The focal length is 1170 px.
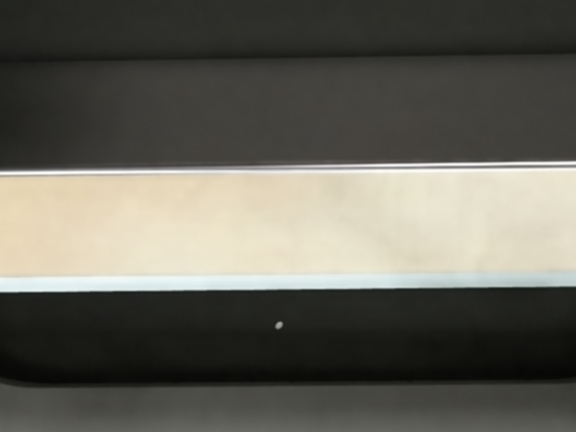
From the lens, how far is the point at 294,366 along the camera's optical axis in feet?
0.54

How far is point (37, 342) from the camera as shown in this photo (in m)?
0.16

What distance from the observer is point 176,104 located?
126 mm

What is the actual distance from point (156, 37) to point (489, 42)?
37 mm

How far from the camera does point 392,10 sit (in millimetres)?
129

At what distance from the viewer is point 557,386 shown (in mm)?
156

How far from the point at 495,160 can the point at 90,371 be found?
0.07 m

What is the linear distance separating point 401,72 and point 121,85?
31mm

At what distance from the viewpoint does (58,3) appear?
0.420 ft

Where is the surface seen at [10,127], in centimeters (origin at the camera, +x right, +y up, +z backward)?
(-2.9, 0.9, -12.3)

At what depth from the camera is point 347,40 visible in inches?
5.16

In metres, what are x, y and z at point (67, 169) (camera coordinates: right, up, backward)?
(-0.022, 0.005, -0.118)

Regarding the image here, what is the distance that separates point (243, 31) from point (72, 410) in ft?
0.19

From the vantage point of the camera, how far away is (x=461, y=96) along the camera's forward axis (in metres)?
0.13

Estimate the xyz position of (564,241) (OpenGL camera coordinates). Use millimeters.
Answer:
(29, -3, -124)

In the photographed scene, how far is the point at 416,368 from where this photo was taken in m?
0.17

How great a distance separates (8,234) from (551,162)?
0.06 metres

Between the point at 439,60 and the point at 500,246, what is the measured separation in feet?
0.07
